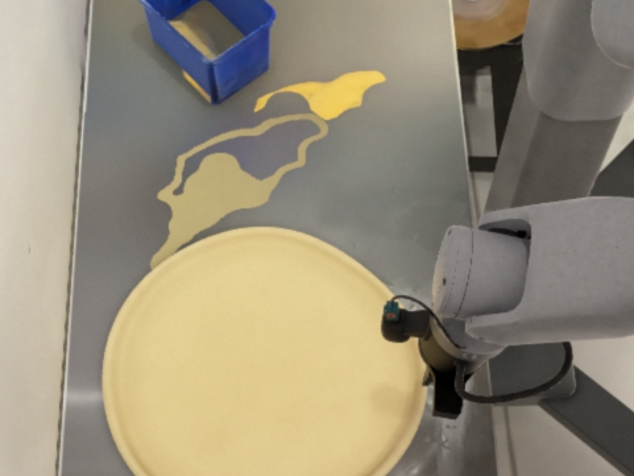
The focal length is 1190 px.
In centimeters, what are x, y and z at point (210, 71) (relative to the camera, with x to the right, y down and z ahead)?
(-12.1, -18.8, 135.4)

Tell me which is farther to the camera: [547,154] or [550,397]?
[550,397]

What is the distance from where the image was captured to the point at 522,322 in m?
0.927

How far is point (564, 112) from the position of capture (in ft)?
4.418

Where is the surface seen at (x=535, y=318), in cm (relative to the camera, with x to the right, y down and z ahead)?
(16.9, 6.2, 91.6)

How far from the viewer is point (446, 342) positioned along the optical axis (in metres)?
1.054

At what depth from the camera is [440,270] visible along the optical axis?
98.1cm

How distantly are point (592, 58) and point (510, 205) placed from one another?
0.372 m

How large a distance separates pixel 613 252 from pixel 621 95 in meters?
0.489

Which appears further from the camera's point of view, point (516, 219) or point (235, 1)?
point (235, 1)

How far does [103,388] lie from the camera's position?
4.099 ft

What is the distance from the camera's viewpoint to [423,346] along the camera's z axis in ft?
3.676

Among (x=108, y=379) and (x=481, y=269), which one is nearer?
(x=481, y=269)

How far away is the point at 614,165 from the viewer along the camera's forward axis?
221.1cm

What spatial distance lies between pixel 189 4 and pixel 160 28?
8.3 centimetres

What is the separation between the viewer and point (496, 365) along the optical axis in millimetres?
1998

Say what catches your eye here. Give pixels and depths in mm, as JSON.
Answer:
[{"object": "round yellow pizza dough", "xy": [240, 390], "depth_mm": 1252}]

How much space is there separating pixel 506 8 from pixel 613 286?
1.254 m
